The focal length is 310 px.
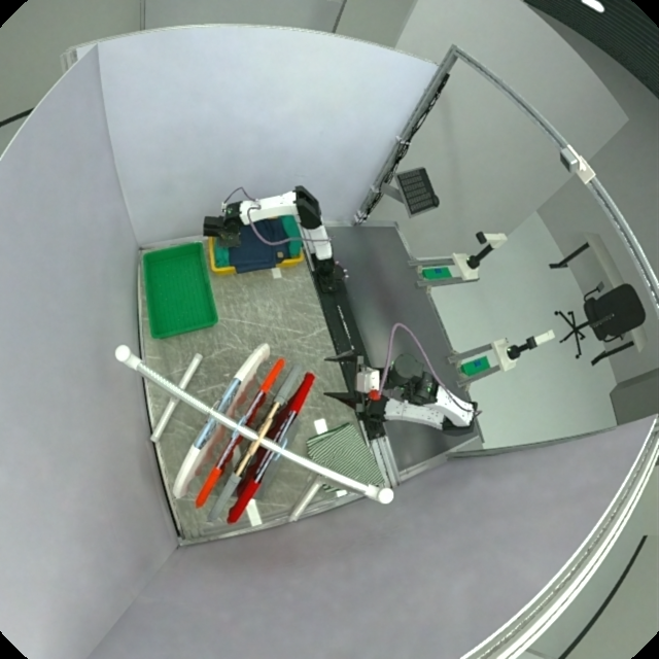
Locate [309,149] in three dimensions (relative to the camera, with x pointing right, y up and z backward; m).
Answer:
(-0.074, 0.663, -1.003)

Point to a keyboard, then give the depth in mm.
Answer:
(422, 189), 1200 mm

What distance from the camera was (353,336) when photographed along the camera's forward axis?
1.228 metres

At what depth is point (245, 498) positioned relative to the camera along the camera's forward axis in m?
0.556

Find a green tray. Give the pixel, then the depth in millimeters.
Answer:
[178, 268], 1129 millimeters

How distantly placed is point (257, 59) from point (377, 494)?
3.560 ft

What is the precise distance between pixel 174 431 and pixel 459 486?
0.908 m

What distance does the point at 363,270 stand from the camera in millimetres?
1374

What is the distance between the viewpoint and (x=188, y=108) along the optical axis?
0.683 metres

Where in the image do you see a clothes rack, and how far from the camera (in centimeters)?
(124, 352), 45.1 centimeters

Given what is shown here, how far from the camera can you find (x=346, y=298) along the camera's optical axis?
128.7 centimetres

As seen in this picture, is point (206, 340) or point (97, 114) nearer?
point (97, 114)

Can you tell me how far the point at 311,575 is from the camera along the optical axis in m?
0.455

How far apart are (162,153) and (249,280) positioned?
60.1 cm

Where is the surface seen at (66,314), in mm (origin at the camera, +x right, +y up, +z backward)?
(-518, 29, -451)

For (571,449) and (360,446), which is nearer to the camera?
(571,449)

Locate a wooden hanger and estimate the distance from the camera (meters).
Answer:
(267,425), 0.487 meters

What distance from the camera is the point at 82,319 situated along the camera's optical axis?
0.531m

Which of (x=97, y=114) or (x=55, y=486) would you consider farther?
(x=97, y=114)

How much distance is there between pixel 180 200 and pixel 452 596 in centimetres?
134.2

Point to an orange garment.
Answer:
[201, 496]

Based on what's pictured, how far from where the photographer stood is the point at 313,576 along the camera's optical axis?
44.9cm
